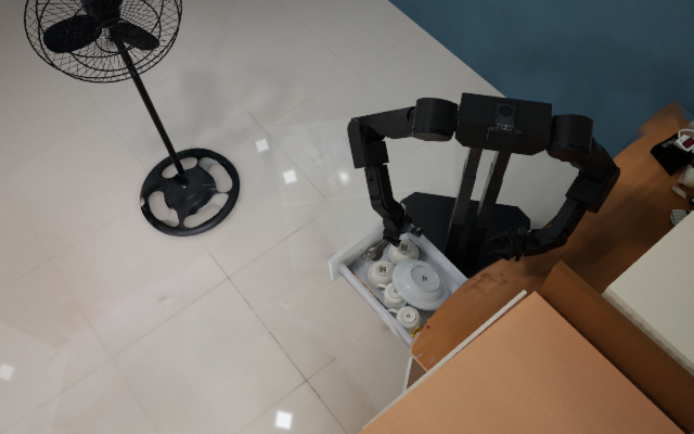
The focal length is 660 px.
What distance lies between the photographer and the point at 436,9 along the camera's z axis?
3.74 metres

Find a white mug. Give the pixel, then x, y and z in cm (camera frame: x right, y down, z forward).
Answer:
(411, 318), at (22.9, 36.0, 233.3)

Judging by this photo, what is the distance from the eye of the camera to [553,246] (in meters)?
2.21

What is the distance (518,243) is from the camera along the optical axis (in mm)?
2193

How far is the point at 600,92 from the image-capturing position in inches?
121.42

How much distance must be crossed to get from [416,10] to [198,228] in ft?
6.00

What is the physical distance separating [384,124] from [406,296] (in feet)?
2.09

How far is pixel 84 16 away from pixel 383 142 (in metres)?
1.08

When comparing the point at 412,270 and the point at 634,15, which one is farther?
the point at 634,15

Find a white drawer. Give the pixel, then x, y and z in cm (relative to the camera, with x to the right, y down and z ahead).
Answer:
(355, 249), at (3.1, 12.0, 246.8)

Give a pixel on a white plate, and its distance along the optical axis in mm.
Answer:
(427, 295), 2363 mm

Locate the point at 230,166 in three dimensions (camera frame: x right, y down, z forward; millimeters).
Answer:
(-617, -267, 3477)

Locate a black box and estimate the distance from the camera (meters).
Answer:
[664,156], 2.514 meters

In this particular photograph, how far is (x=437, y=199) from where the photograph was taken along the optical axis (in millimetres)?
3099

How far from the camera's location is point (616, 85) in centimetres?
297.5

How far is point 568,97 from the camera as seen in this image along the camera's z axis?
3276 millimetres

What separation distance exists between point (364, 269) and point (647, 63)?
1484 millimetres

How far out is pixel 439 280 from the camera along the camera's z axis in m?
2.43

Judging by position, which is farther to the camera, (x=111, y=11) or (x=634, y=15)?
(x=634, y=15)

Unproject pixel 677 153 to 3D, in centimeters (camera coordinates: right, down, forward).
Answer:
(126.5, -24.3, 251.8)

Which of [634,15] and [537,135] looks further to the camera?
[634,15]
